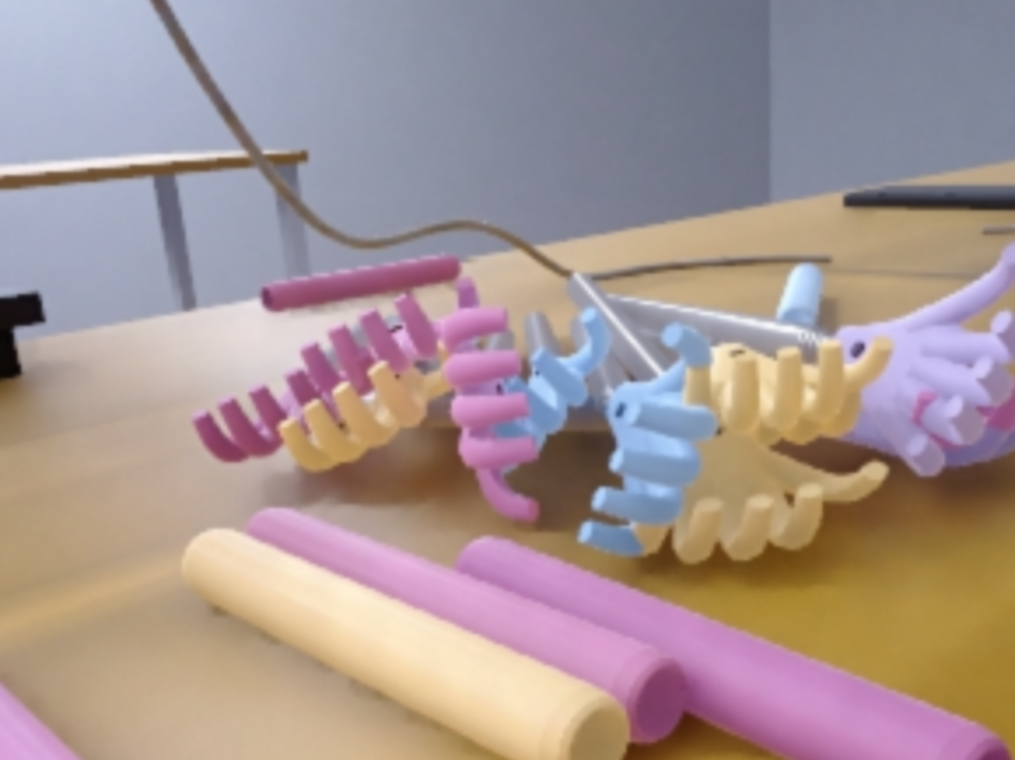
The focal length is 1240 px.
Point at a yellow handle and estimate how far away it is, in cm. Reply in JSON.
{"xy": [236, 569], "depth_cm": 20.5}
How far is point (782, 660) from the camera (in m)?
0.157
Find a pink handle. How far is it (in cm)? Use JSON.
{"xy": [841, 709], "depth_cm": 14.7}
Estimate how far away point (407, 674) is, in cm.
16.9
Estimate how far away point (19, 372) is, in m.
0.431
